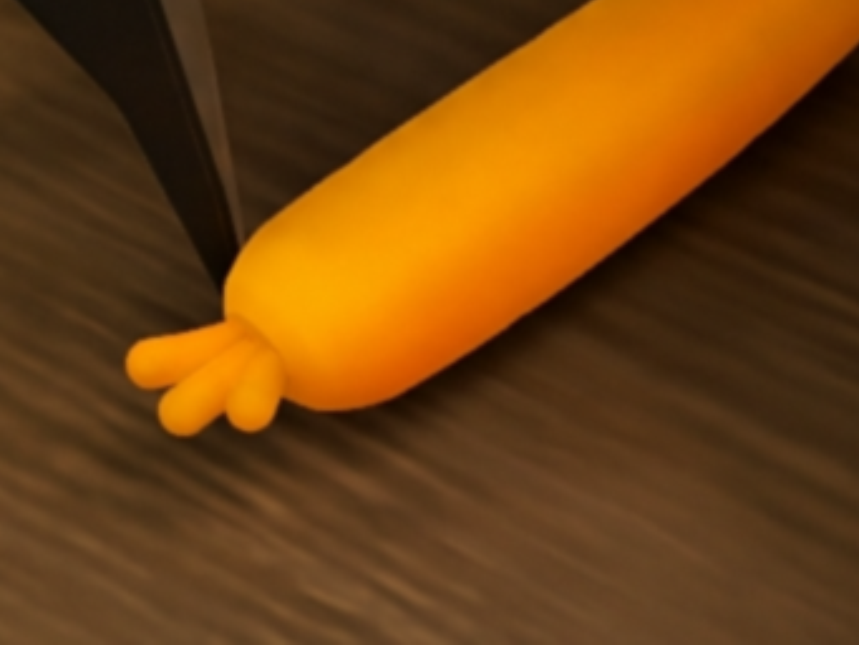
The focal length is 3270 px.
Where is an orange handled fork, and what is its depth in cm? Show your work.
Pixel: (656, 74)
Edges: (490, 68), (612, 251)
Apparent span = √((612 - 490)² + (251 - 68)²) = 220 px
True span ≈ 2.1 cm
Depth = focal length · true span / apparent span = 3270 · 2.1 / 220 = 31.2 cm
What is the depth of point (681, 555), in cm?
29.0
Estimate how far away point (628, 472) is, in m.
0.298
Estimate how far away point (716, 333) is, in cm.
30.8
